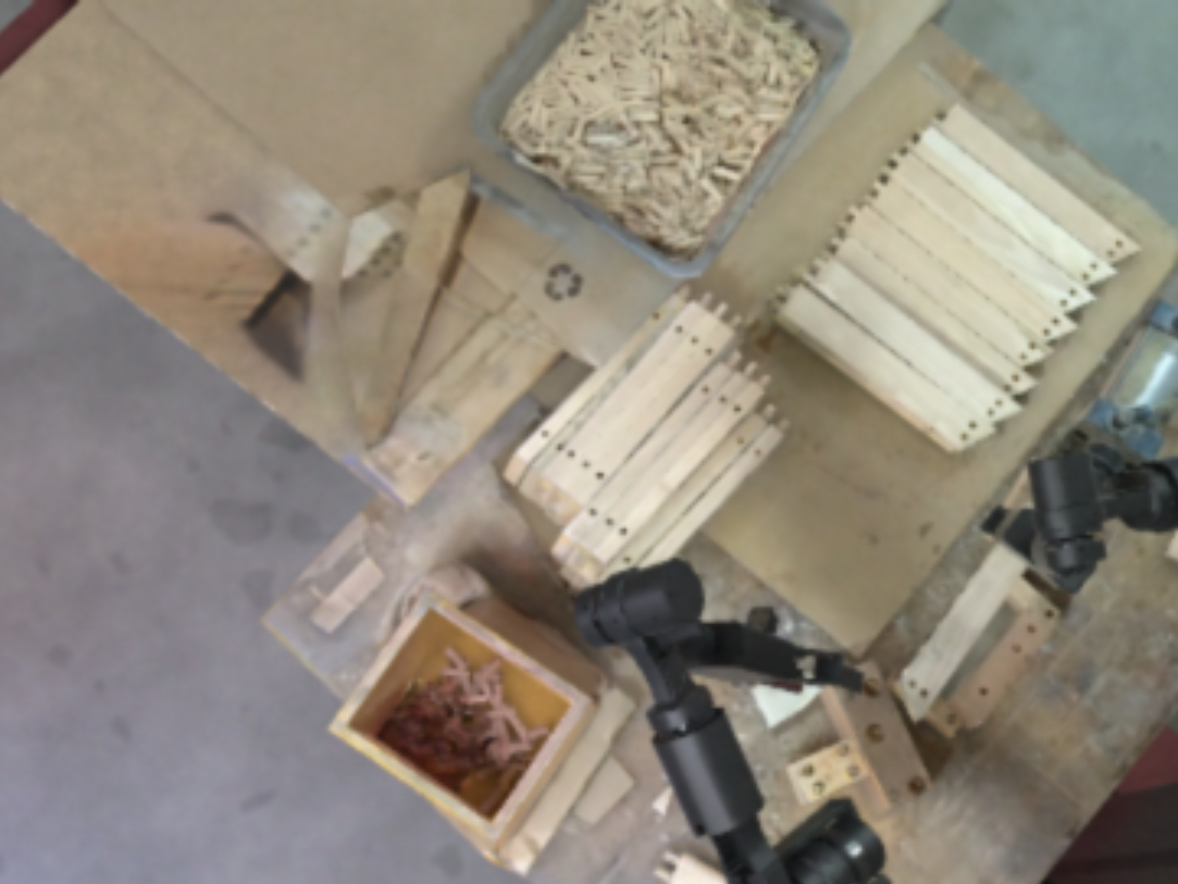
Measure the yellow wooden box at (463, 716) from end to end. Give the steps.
Real span: about 21.8 cm
Edges: (378, 658), (551, 776)
Span in pixels = sqrt((551 - 378)^2 + (776 - 658)^2) = 209 px
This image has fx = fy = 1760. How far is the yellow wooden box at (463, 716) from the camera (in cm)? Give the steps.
Distance from the camera = focal length * real span / span in pixels = 1760 * 21.8 / 209 = 183.6 cm
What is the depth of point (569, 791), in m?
1.959
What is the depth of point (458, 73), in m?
2.052
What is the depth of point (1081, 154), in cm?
220.6
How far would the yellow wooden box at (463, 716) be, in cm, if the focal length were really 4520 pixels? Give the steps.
Distance from the camera = focal length * real span / span in pixels = 4520 * 21.8 / 209 = 471.5 cm
